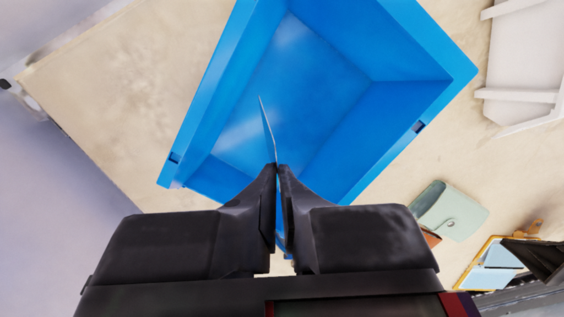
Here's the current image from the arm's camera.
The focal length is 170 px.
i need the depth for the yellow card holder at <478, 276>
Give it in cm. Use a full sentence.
From the viewpoint of this photo, the yellow card holder at <478, 276> is 36.1 centimeters away.
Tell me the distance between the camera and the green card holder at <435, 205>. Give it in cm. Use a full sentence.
The estimated depth of the green card holder at <435, 205> from the camera is 26.4 centimeters.
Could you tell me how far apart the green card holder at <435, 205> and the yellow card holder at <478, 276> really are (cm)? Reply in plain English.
Straight-line distance, the green card holder at <435, 205> to the yellow card holder at <478, 276>: 26.7 centimeters.
